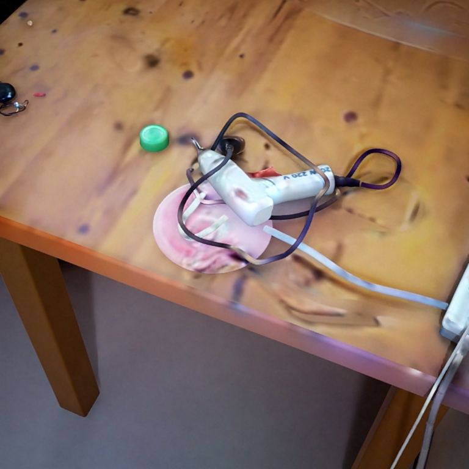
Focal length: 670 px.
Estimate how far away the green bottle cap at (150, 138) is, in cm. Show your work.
True size ~ 3.0 cm
Endpoints: (139, 138), (169, 138)
Size in the image = 169 - 139 = 30 px
Distance = focal length * true size / size in the image = 670 * 3.0 / 30 = 67.0 cm
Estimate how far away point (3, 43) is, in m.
0.800
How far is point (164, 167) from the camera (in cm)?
68.4
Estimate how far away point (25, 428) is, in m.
1.253
